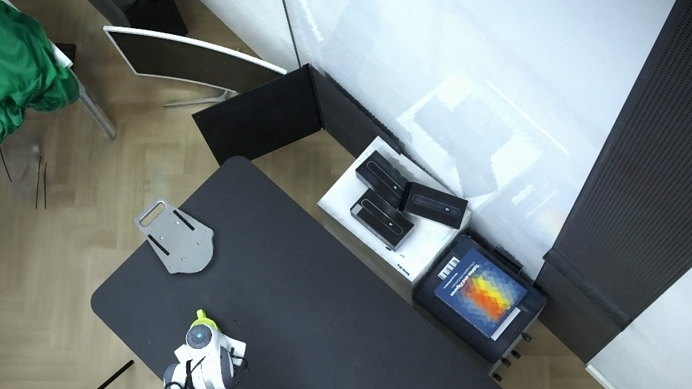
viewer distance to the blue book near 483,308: 3.44 m
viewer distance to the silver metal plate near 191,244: 3.31 m
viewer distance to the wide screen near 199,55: 3.91 m
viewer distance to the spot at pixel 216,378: 2.69 m
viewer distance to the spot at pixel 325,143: 4.21 m
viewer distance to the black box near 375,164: 3.51 m
